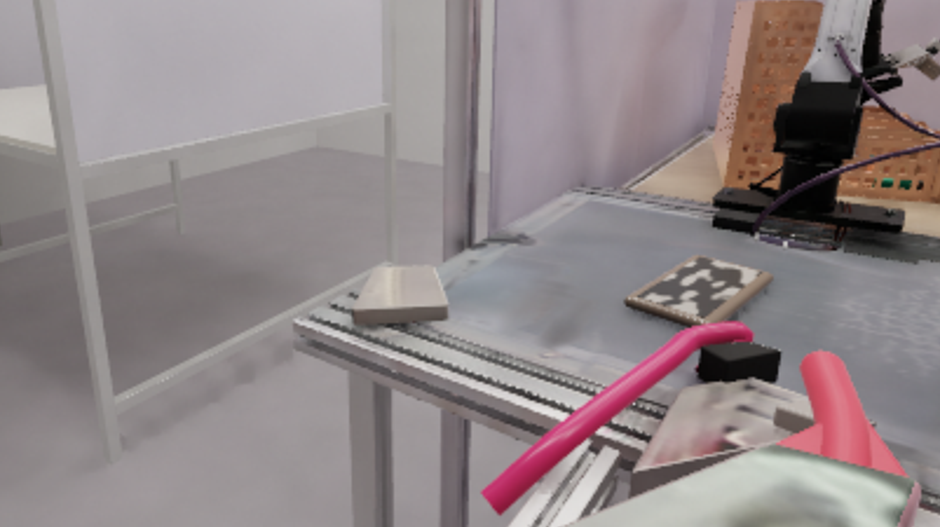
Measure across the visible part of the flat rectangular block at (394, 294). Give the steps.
Actual size ≈ 7.7 cm
Opposite edges: (359, 296), (442, 292)
Size in the image = √((442 - 359)² + (296 - 292)²) = 83 px
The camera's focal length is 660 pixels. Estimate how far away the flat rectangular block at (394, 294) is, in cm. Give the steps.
Depth = focal length · actual size / size in the image = 660 · 7.7 / 83 = 61.2 cm
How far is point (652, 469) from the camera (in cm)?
38.7
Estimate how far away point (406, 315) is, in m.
0.584
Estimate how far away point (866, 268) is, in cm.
69.2
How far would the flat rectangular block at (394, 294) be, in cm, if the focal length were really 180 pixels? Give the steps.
Depth = focal length · actual size / size in the image = 180 · 7.7 / 83 = 16.7 cm
